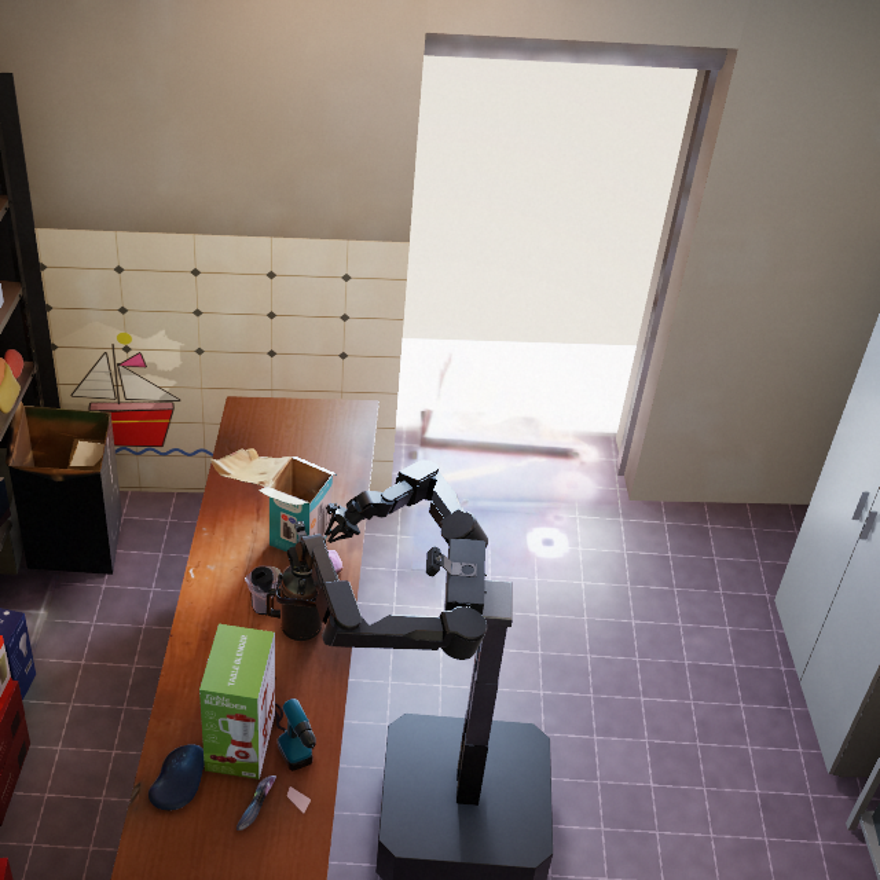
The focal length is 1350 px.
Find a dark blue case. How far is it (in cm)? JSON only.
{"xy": [186, 770], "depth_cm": 389.1}
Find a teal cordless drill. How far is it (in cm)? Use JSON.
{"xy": [293, 754], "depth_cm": 392.2}
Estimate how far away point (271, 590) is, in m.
4.25
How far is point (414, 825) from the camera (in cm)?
470.0
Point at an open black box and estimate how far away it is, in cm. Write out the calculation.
Pixel: (63, 497)
Opposite edges: (57, 570), (69, 409)
Span in pixels = sqrt((69 - 57)^2 + (570 - 409)^2) = 161 px
Actual span ≈ 69.2 cm
Distance from the camera = focal length * actual span / span in pixels = 1350 * 69.2 / 161 = 580.2 cm
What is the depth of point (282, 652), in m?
4.27
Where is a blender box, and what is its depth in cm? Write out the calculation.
Pixel: (234, 667)
Opposite edges: (237, 627), (237, 775)
Span in pixels = 775 - 627 = 148 px
Actual span ≈ 44.5 cm
Distance from the camera = focal length * actual span / span in pixels = 1350 * 44.5 / 148 = 405.9 cm
